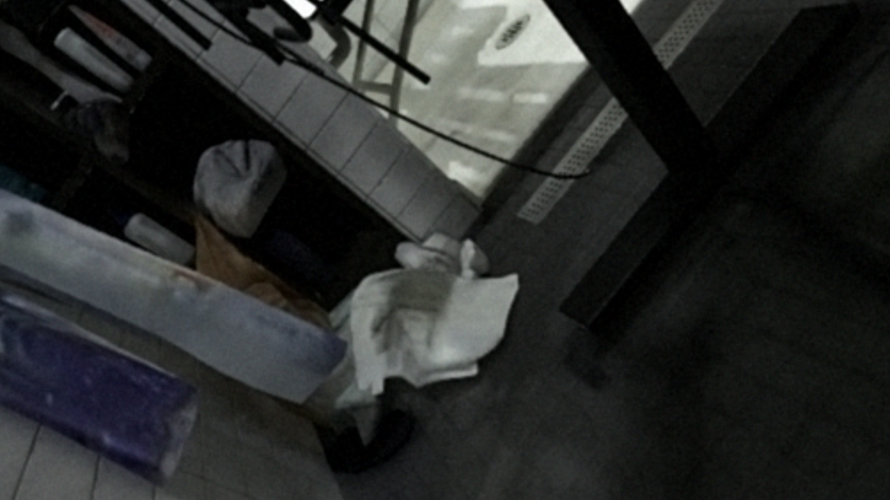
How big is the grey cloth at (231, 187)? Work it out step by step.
True span ~ 15.9 cm
Opposite edges: (214, 217), (259, 141)
Span in the image = sqrt((259 - 214)**2 + (217 - 141)**2) = 88 px
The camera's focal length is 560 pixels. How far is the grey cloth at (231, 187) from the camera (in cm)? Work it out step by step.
Depth = focal length * true span / span in the image = 560 * 15.9 / 88 = 101.2 cm
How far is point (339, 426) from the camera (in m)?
1.108
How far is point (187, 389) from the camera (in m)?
0.737
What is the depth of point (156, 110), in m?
1.091
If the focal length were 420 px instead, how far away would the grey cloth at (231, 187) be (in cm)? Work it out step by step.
Depth = focal length * true span / span in the image = 420 * 15.9 / 88 = 75.9 cm
